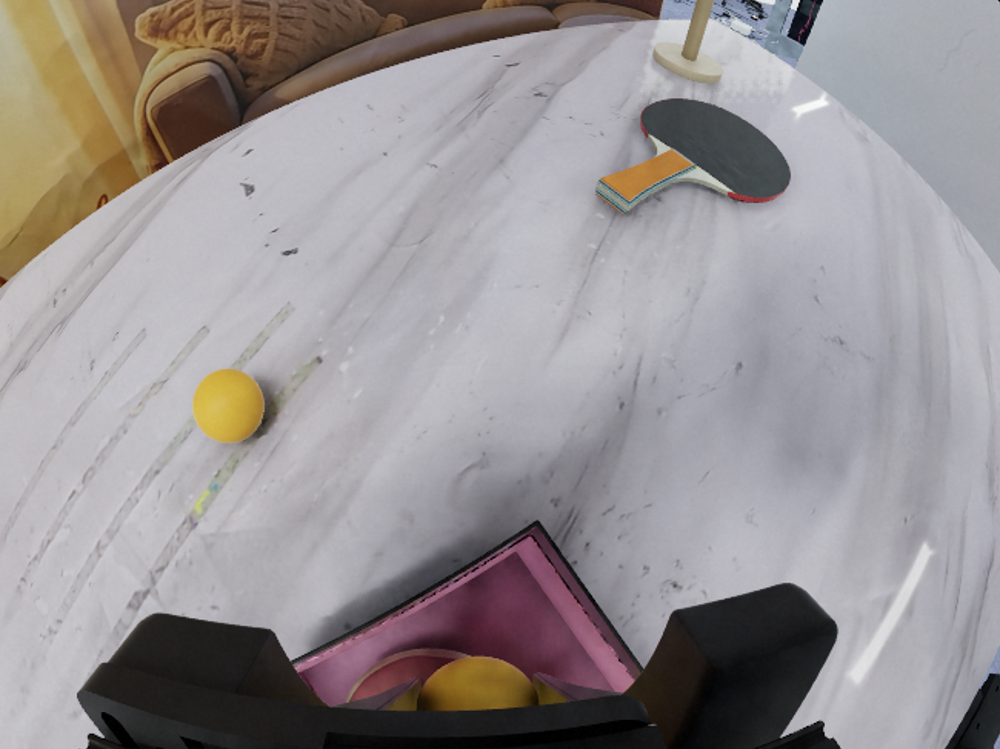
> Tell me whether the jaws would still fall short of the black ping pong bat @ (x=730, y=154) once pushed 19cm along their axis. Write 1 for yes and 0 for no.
1
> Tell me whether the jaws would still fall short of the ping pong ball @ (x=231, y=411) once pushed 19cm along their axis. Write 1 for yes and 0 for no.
0
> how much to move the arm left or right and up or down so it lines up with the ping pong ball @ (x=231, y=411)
Left 11.7cm, up 7.0cm
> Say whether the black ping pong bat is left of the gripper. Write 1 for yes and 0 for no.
0
